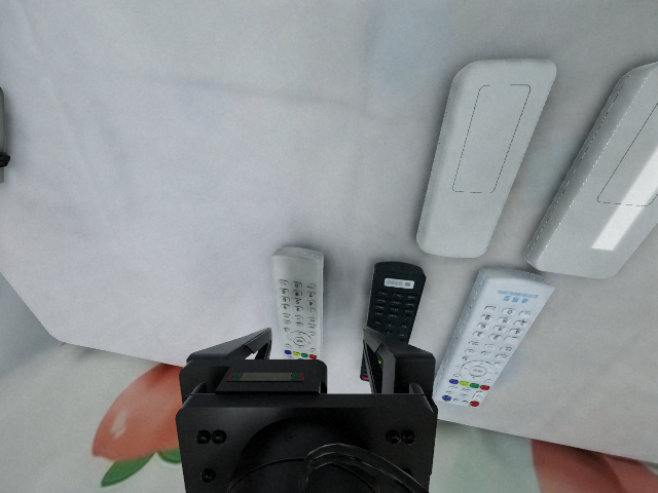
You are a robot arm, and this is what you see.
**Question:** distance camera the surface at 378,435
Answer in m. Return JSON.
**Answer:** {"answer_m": 0.088}

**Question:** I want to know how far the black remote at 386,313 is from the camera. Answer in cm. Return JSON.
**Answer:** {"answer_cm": 21.8}

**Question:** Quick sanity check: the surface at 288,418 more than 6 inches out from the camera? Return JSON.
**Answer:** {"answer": false}

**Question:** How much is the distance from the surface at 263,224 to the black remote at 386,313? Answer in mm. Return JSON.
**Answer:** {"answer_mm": 149}

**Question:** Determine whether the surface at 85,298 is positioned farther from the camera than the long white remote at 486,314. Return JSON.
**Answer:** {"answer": true}

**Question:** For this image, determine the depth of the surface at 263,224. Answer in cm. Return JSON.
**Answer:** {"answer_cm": 21.7}

